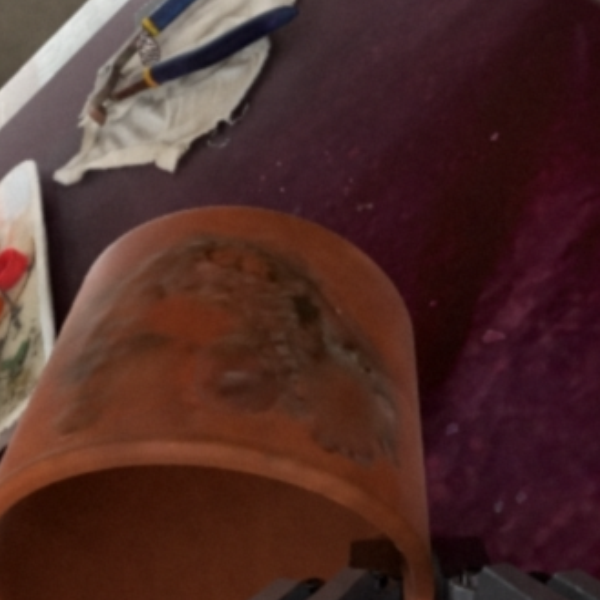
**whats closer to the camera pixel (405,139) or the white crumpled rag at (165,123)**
pixel (405,139)

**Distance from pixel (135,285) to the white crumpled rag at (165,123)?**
~38.7 cm

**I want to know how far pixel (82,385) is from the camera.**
~18.0 cm

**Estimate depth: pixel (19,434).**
~18.6 cm

